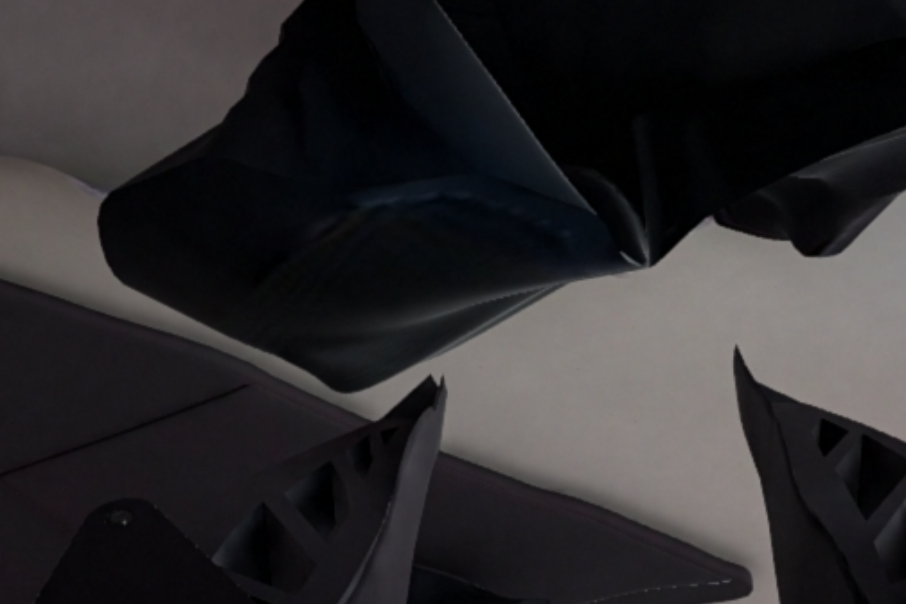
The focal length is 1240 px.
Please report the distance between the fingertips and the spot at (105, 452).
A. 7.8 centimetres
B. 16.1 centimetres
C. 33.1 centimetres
C
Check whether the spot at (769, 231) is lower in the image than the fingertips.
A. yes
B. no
B
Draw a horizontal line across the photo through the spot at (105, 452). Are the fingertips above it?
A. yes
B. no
A
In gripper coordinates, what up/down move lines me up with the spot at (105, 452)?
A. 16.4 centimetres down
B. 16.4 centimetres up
A
